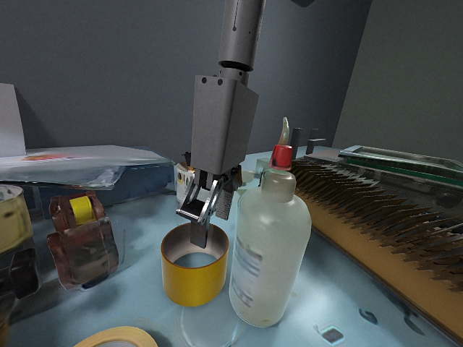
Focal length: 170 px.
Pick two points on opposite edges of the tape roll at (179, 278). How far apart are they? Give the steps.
Actual size ≈ 8.0 cm
Edge pixels: (161, 264), (226, 264)
Size in the image = 226 − 161 = 65 px
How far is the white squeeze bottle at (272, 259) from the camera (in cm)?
16.3
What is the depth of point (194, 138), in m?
0.18
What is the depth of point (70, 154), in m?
0.35
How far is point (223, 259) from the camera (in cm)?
20.6
